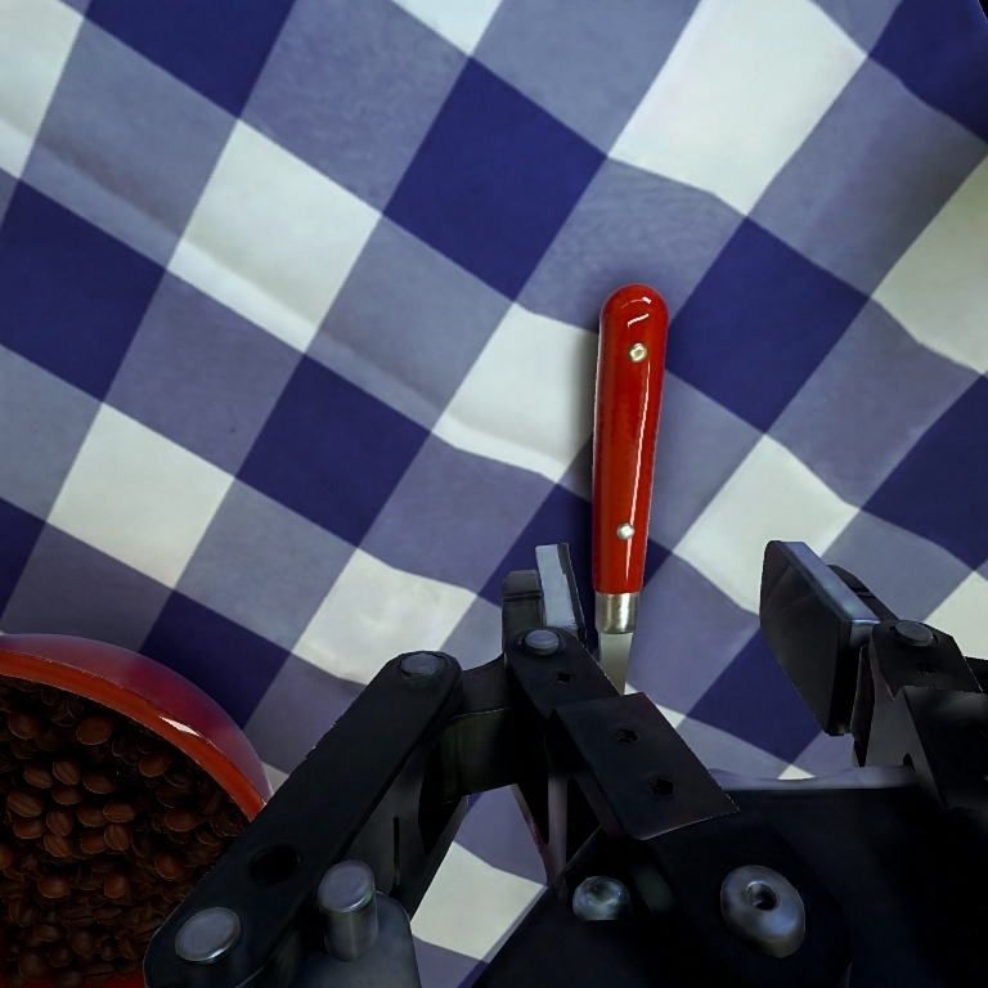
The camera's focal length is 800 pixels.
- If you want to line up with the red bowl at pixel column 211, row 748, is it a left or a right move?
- left
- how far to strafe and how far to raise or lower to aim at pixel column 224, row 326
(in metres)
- 0.108 m to the left and 0.043 m up
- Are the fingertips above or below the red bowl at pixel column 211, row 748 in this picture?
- above
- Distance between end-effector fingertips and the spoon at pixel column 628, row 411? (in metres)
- ~0.060 m
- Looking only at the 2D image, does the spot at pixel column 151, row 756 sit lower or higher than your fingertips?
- lower
